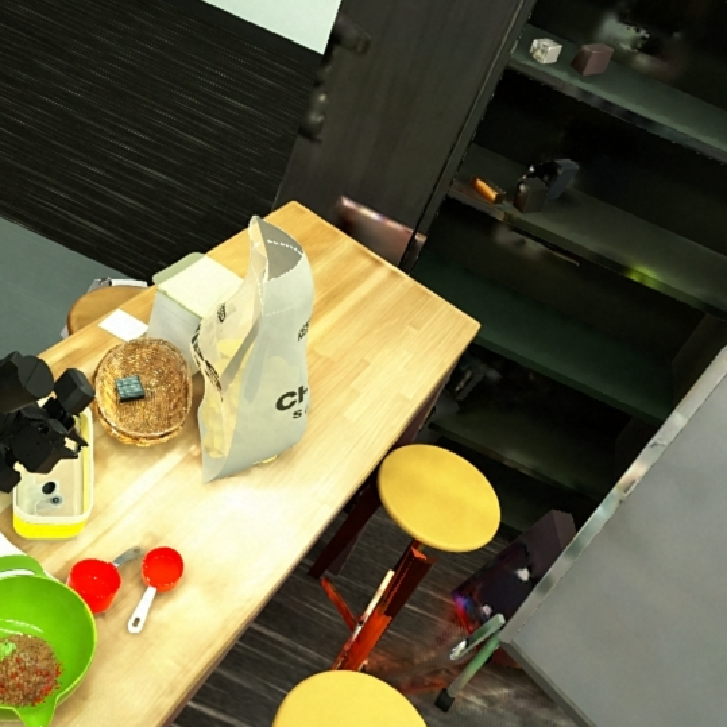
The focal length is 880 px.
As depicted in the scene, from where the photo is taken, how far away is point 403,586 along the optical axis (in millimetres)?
2057

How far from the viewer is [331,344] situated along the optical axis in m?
1.914

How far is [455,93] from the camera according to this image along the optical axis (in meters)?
2.199

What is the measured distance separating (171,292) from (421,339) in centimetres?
65.3

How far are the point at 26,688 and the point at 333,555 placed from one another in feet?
4.774

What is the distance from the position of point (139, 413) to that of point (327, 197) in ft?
3.639

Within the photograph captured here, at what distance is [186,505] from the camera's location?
4.837 ft

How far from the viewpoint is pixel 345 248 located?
2.213m

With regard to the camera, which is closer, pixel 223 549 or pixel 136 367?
pixel 223 549

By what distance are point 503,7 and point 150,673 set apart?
1.629 m

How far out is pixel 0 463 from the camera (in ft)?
3.889

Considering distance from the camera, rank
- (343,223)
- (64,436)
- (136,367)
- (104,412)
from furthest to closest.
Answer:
(343,223)
(136,367)
(104,412)
(64,436)

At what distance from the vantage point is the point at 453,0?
207.4 cm

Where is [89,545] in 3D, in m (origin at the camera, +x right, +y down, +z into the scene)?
(-0.419, 0.278, 1.357)

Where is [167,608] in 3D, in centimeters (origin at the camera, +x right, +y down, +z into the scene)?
(-29.1, 36.5, 132.6)

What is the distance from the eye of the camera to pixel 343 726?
1627 mm

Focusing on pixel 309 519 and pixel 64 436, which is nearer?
pixel 64 436
